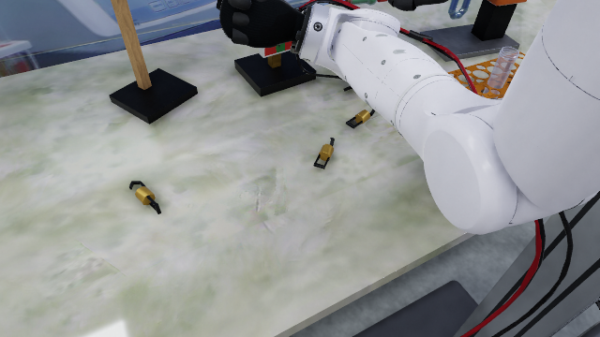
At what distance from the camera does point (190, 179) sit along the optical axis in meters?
0.62

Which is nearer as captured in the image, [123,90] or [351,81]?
[351,81]

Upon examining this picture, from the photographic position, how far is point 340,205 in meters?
0.59

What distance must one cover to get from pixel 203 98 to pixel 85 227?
0.33 meters

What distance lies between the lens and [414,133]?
0.40m

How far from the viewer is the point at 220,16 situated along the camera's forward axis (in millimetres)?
556

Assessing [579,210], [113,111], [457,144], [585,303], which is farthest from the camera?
[113,111]

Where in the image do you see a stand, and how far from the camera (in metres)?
(170,93), 0.745 metres

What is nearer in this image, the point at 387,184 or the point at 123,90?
the point at 387,184

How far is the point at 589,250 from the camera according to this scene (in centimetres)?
43.4

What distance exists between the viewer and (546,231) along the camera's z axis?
47.6 cm

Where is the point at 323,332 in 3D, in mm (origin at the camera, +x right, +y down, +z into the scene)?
(73, 500, 1191)

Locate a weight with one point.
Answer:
(328, 153)

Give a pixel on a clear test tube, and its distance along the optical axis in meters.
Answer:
(502,64), 0.682 meters

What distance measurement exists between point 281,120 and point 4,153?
1.528ft

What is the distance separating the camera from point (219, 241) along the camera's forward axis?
541 millimetres

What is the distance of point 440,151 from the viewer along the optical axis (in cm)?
32.4

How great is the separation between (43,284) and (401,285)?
1.08 m

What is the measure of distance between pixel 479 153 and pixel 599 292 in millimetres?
299

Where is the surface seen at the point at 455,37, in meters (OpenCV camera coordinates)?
(0.369, -0.311, 0.932)
